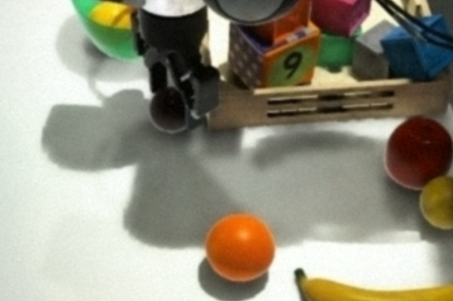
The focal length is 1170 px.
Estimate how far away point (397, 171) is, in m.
1.28
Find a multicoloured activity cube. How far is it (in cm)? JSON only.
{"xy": [258, 56], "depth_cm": 135.2}
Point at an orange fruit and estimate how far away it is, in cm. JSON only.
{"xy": [242, 261], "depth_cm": 118.7}
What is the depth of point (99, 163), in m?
1.36
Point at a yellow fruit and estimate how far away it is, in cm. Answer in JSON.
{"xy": [440, 199], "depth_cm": 123.3}
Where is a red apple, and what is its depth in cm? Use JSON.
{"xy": [419, 151], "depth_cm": 125.8}
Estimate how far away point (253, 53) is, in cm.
136.1
